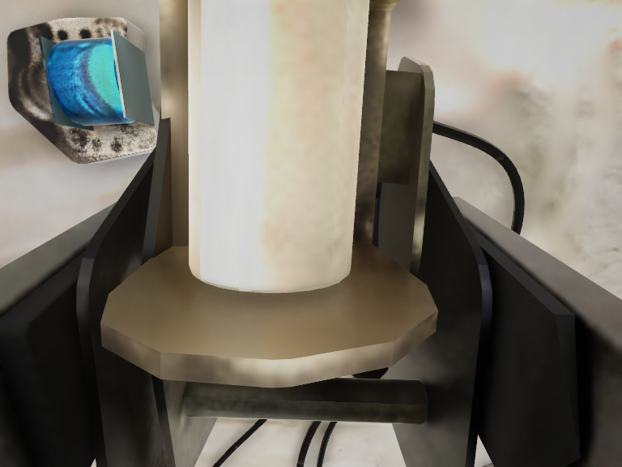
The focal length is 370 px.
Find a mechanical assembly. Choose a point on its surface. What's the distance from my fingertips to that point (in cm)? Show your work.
Where the fingertips would meet: pixel (298, 252), depth ≈ 7.6 cm
Mechanical assembly: pixel (352, 268), depth ≈ 4.4 cm
Ahead = object depth − fingertip depth = 4.4 − 7.6 = -3.2 cm
Right of the fingertips ≈ 0.8 cm
Down from the fingertips ≈ 0.0 cm
Total distance = √(ahead² + right² + down²) = √((-3.2)² + 0.8² + 0.0²) = 3.3 cm
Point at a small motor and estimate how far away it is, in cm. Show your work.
Location: (109, 119)
Edges: (10, 103), (148, 78)
Apparent span = √((148 − 10)² + (103 − 78)²) = 140 px
Actual span ≈ 6.6 cm
Distance from the camera = focal length × actual span ÷ apparent span = 370 × 6.6 ÷ 140 = 17.4 cm
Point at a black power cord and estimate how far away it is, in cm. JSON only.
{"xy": [490, 151], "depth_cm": 17.1}
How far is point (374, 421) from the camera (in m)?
0.065
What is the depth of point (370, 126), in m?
0.054
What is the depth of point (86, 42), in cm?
15.0
